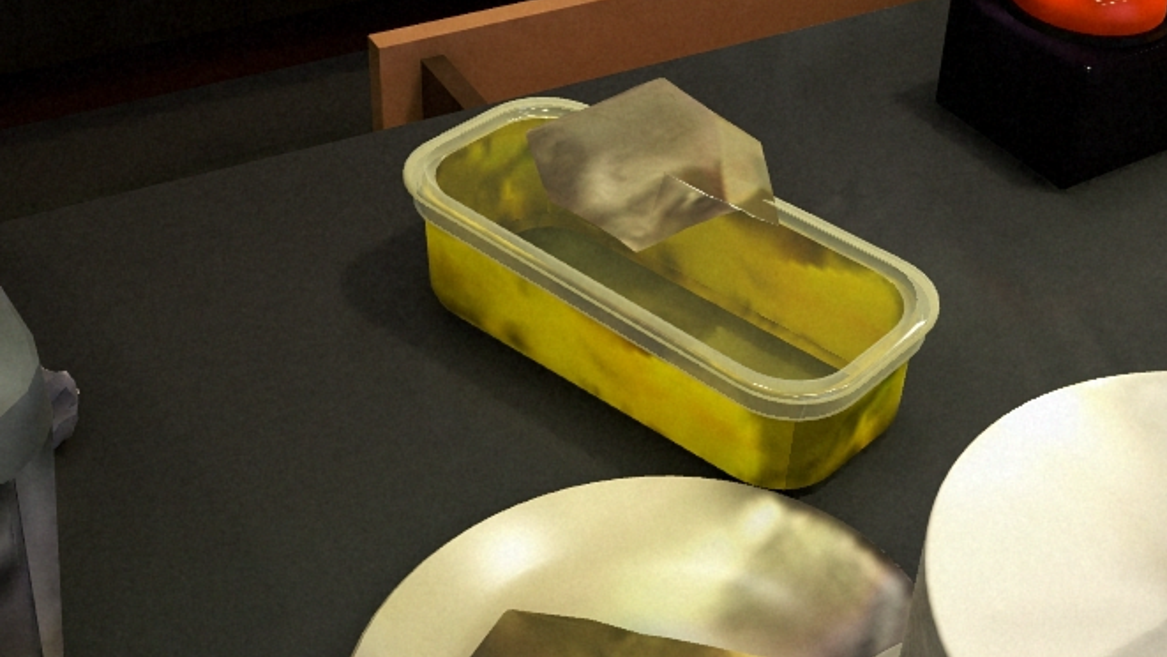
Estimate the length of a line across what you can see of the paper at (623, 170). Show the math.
True size ≈ 10.4 cm
Opposite edges: (543, 187), (760, 143)
Size in the image = √((760 − 543)² + (187 − 143)²) = 221 px
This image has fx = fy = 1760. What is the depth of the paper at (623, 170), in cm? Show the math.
Depth = focal length × true size / size in the image = 1760 × 10.4 / 221 = 82.8 cm
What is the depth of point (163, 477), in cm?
71.9
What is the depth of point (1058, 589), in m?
0.398
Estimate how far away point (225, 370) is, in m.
0.776
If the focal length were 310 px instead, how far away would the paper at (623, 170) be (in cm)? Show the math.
Depth = focal length × true size / size in the image = 310 × 10.4 / 221 = 14.6 cm
